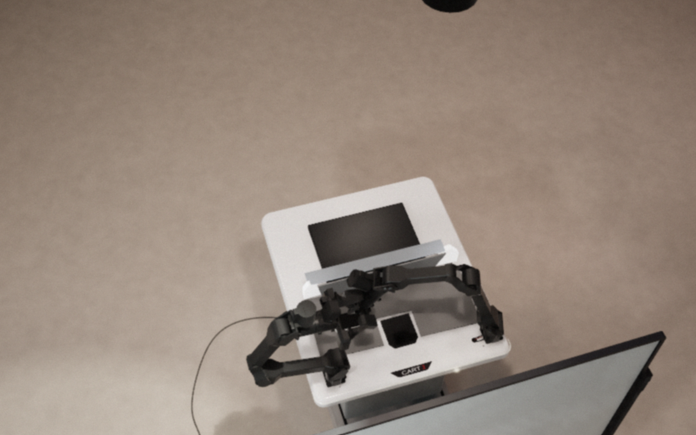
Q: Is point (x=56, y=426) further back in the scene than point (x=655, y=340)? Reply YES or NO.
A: YES
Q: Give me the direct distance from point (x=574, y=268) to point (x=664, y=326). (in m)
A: 0.47 m
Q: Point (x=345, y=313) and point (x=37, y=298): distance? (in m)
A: 1.67 m
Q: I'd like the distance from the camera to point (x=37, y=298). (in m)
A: 3.85 m
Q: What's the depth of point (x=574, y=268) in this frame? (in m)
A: 3.97 m
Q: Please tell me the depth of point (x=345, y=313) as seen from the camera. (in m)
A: 2.94 m
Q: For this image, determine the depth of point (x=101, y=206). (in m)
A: 4.15 m
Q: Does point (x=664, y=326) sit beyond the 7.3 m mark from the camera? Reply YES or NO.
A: NO
